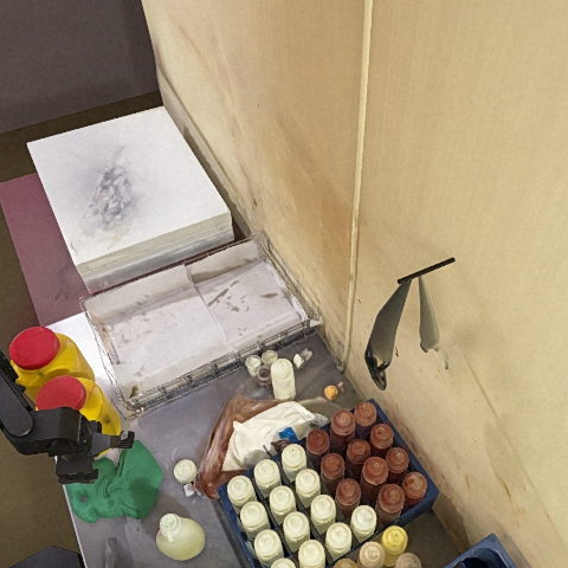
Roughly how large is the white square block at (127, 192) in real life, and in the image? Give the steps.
Actual size ≈ 50.9 cm
Edges: (56, 219), (200, 165)
Apparent size = √((200 − 56)² + (219 − 165)²) = 154 px
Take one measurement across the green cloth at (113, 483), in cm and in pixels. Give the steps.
Actual size ≈ 17.3 cm
Edges: (101, 458), (130, 517)
Apparent size = √((130 − 101)² + (517 − 458)²) = 66 px
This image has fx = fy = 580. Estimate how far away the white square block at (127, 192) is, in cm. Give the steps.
Depth = focal length × actual size ÷ apparent size = 580 × 50.9 ÷ 154 = 191.7 cm
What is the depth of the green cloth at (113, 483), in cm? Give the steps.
Depth = focal length × actual size ÷ apparent size = 580 × 17.3 ÷ 66 = 152.0 cm
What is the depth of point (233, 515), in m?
1.321
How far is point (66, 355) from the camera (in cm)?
144.6
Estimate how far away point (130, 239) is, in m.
1.860
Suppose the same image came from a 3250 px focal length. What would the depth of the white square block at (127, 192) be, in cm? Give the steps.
Depth = focal length × actual size ÷ apparent size = 3250 × 50.9 ÷ 154 = 1074.2 cm
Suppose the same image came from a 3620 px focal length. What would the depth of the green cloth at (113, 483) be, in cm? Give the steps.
Depth = focal length × actual size ÷ apparent size = 3620 × 17.3 ÷ 66 = 948.9 cm
